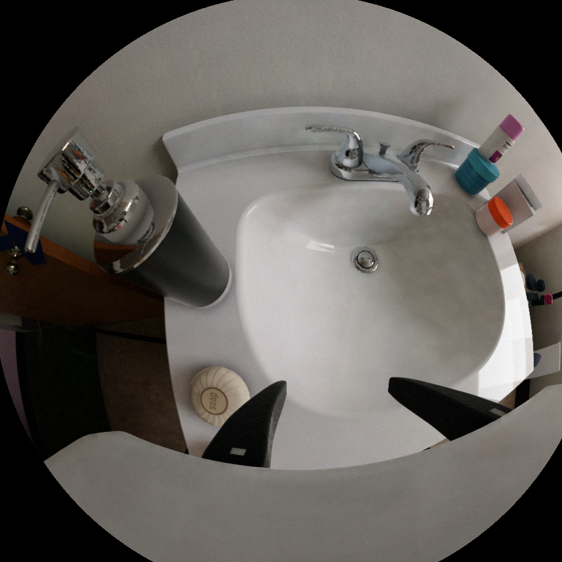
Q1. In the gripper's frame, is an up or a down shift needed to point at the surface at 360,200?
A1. Up

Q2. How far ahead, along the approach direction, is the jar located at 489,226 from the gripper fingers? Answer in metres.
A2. About 0.077 metres

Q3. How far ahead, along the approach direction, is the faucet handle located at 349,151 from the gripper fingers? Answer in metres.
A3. About 0.057 metres

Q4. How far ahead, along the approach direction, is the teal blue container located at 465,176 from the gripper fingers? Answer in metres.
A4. About 0.086 metres

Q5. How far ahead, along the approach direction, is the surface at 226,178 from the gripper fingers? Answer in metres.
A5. About 0.093 metres

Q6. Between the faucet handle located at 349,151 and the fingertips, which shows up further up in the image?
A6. The faucet handle located at 349,151

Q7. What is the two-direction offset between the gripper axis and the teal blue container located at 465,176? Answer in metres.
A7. Right 0.273 metres, then up 0.291 metres

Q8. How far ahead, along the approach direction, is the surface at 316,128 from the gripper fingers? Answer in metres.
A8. About 0.020 metres

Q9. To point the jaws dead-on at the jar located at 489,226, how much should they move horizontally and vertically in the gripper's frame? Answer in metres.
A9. Right 0.291 metres, then up 0.190 metres

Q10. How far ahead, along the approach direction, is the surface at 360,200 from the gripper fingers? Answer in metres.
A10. About 0.130 metres

